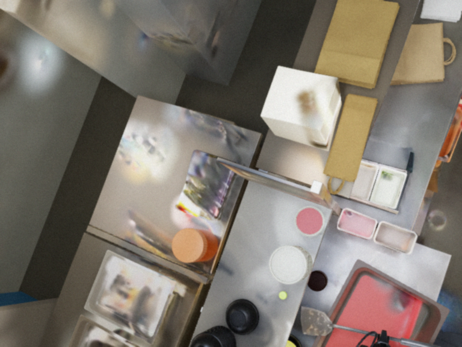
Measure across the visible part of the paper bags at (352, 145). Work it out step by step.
Real span ≈ 10.4 cm
Edge pixels: (333, 140), (364, 149)
Span in the image = √((364 − 333)² + (149 − 140)²) = 32 px
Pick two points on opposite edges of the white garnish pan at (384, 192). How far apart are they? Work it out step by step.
Real span ≈ 10.6 cm
Edge pixels: (375, 183), (401, 191)
Span in the image = √((401 − 375)² + (191 − 183)²) = 27 px
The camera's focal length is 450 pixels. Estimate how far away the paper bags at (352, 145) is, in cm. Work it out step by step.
Depth = focal length × real span ÷ span in the image = 450 × 10.4 ÷ 32 = 146.2 cm
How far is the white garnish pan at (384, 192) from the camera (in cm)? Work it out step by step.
Depth = focal length × real span ÷ span in the image = 450 × 10.6 ÷ 27 = 176.7 cm
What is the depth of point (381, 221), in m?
1.677
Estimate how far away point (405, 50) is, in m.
1.905
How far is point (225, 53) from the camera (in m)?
2.892
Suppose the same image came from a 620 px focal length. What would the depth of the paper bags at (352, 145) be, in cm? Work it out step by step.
Depth = focal length × real span ÷ span in the image = 620 × 10.4 ÷ 32 = 201.5 cm
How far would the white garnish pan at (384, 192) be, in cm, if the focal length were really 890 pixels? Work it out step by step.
Depth = focal length × real span ÷ span in the image = 890 × 10.6 ÷ 27 = 349.4 cm
